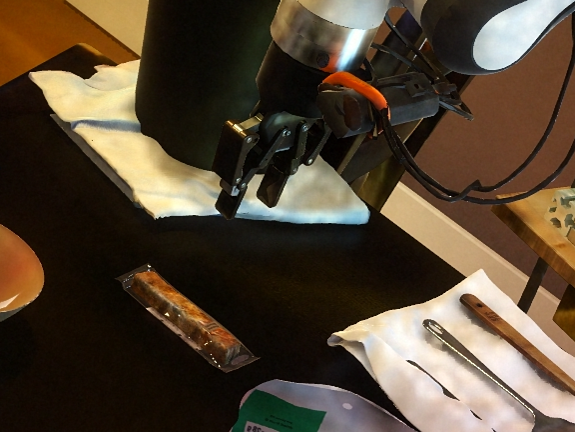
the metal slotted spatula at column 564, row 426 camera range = 2.64 meters
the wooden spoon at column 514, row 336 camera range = 2.73 meters
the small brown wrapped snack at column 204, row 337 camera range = 2.57 meters
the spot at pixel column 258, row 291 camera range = 2.70 meters
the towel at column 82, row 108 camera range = 2.84 meters
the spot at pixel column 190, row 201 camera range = 2.75 meters
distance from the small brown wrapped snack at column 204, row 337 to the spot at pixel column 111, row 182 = 0.28 meters
